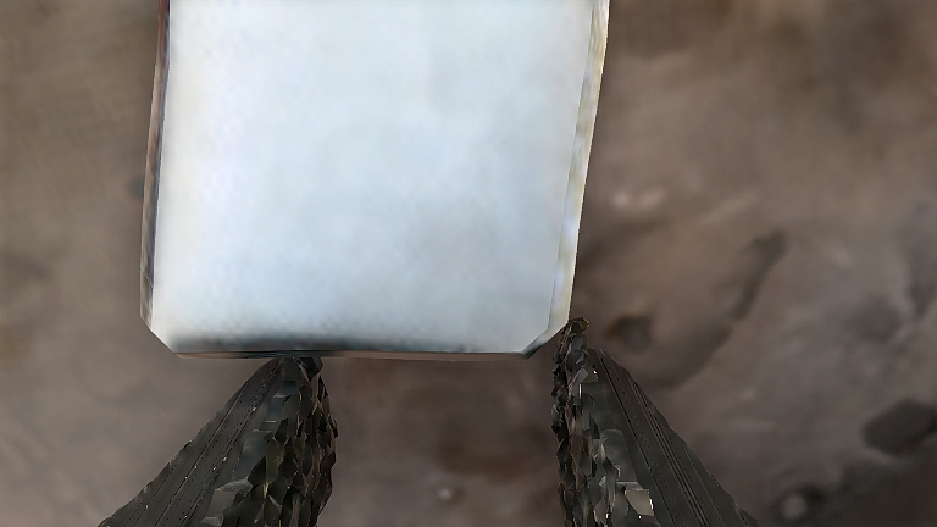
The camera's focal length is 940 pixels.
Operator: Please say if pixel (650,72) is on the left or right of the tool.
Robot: Right
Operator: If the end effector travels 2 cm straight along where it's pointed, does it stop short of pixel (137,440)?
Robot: No
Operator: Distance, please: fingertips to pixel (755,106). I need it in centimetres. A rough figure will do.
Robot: 5 cm
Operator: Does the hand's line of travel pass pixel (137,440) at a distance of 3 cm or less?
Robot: No
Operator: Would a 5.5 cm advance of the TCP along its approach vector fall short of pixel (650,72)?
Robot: No
